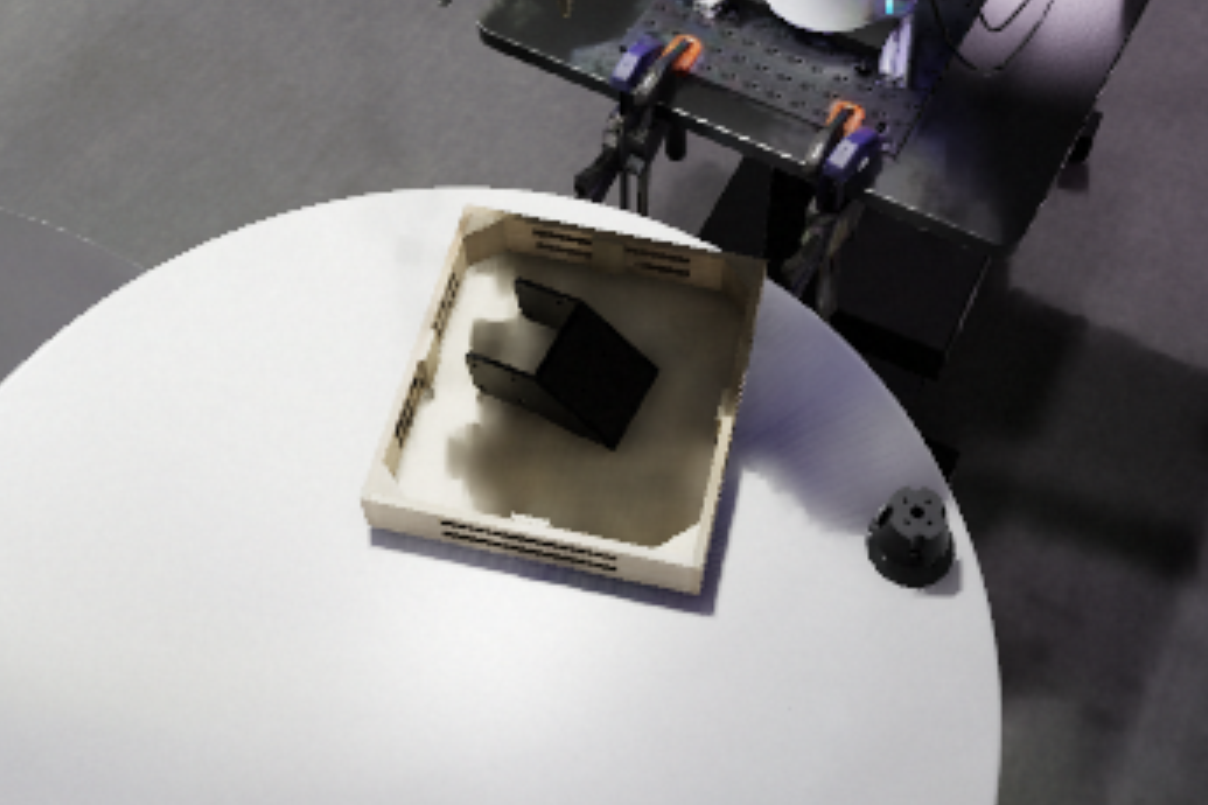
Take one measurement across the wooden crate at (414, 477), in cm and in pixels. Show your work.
Real span ≈ 30.4 cm
Opposite edges: (527, 559), (597, 227)
Apparent span = √((597 - 527)² + (559 - 227)²) = 339 px
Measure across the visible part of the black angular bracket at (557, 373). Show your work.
Real span ≈ 10.2 cm
Opposite edges: (539, 416), (587, 307)
Apparent span = √((587 - 539)² + (416 - 307)²) = 119 px
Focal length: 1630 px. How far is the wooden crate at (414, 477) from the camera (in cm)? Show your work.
Depth = focal length × real span / apparent span = 1630 × 30.4 / 339 = 146.2 cm
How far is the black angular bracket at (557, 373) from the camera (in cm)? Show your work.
Depth = focal length × real span / apparent span = 1630 × 10.2 / 119 = 139.7 cm
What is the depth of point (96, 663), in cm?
127.4
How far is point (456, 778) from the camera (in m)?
1.228
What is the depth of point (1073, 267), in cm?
281.2
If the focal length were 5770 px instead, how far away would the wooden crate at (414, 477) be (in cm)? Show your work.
Depth = focal length × real span / apparent span = 5770 × 30.4 / 339 = 517.4 cm
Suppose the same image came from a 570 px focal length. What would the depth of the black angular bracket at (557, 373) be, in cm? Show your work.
Depth = focal length × real span / apparent span = 570 × 10.2 / 119 = 48.9 cm
